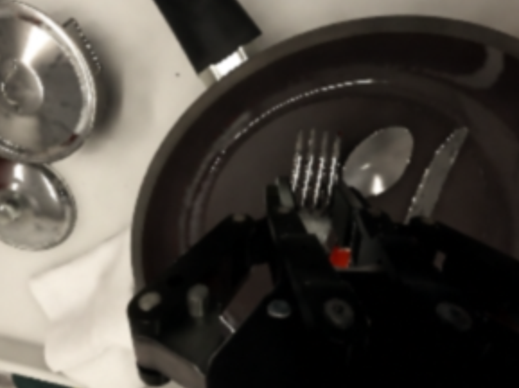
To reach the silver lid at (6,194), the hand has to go left.
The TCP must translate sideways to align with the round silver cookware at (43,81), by 15.7 cm to the left.
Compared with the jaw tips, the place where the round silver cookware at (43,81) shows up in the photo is higher.
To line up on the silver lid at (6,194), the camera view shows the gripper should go down.
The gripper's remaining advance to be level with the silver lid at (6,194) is 6.5 cm.
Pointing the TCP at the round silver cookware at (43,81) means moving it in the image up.
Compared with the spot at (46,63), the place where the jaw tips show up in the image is lower.
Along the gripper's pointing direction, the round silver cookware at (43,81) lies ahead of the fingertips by 4.0 cm.
